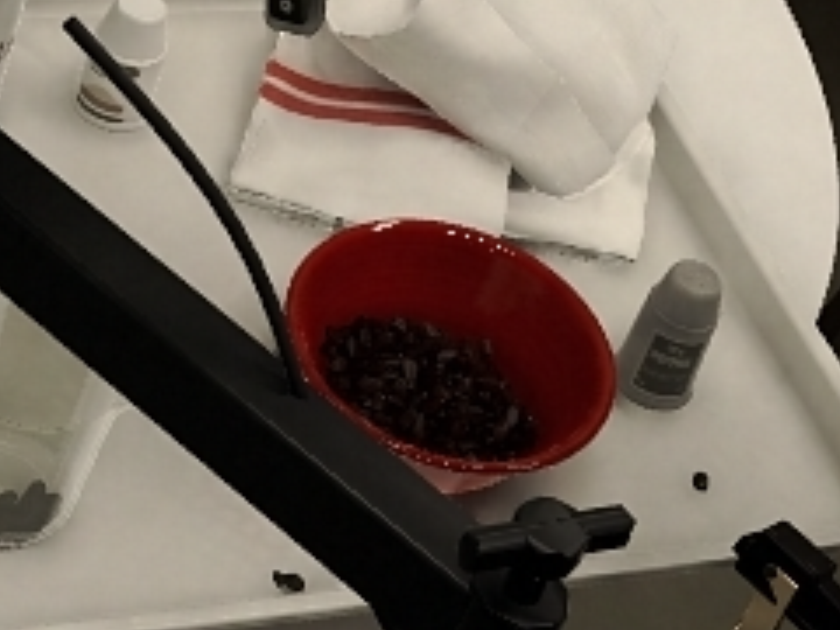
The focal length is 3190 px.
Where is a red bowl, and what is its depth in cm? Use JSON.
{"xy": [554, 334], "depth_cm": 155.9}
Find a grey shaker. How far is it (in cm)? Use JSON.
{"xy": [666, 376], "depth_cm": 158.8}
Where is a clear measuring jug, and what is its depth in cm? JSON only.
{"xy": [8, 386], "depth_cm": 142.9}
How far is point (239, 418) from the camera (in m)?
0.734
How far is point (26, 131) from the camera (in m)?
1.621
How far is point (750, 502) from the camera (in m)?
1.567
